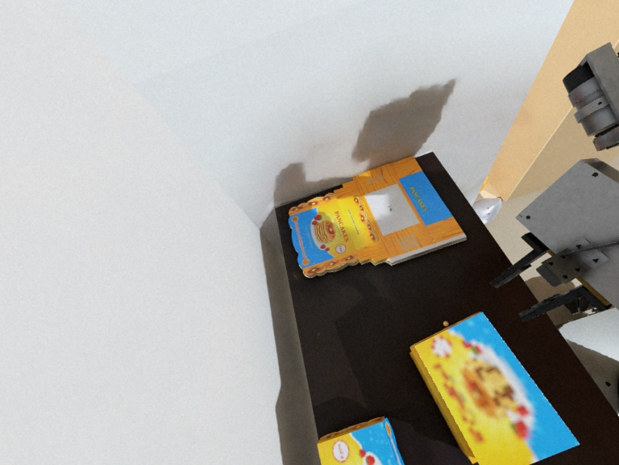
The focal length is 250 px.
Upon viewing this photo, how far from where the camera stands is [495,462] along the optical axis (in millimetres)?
283

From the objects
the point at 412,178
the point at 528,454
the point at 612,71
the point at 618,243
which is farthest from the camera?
the point at 412,178

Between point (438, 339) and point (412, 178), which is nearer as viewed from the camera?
point (438, 339)

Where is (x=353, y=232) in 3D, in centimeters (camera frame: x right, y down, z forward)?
(13.4, -0.1, 64.0)

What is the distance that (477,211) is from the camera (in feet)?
3.603

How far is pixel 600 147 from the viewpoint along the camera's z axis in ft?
1.096

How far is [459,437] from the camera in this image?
355mm

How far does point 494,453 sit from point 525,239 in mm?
268

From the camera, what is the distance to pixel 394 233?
1.973ft

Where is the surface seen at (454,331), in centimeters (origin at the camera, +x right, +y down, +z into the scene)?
(22.8, 14.8, 35.3)

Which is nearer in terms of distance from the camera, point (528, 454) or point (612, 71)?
point (528, 454)

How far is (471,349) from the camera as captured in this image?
33.5 cm

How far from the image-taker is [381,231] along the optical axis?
616mm

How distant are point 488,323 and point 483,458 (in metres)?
0.163

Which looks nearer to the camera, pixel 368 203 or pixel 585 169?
pixel 585 169

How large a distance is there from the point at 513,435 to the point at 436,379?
9.9cm

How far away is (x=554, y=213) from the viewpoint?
24.0 centimetres

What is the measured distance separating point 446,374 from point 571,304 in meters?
0.996

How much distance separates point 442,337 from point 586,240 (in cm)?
21.6

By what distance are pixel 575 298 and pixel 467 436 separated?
21.9 centimetres

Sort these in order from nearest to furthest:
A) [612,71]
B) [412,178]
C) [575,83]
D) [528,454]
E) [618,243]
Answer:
[618,243] < [528,454] < [612,71] < [575,83] < [412,178]

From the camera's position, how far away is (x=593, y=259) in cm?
21.5

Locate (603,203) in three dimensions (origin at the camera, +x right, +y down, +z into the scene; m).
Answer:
(0.283, -0.028, 0.205)
